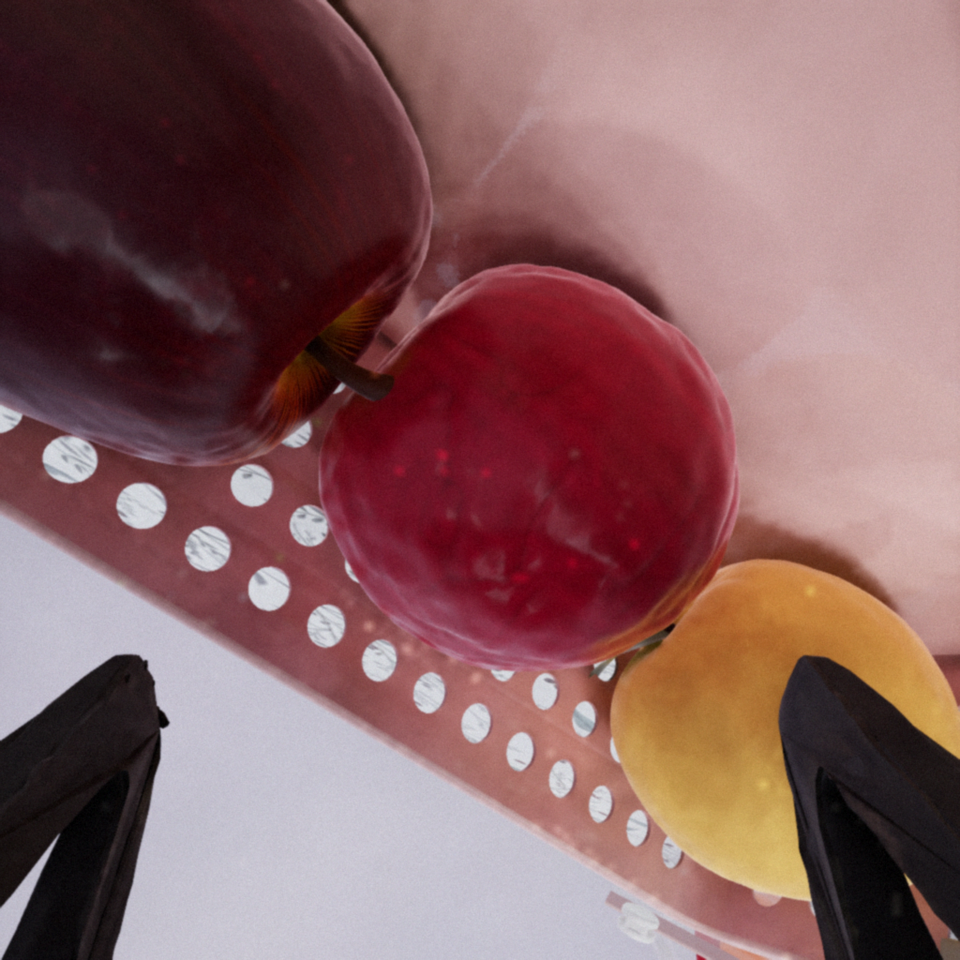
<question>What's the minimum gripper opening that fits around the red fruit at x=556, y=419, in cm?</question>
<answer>roughly 6.7 cm</answer>
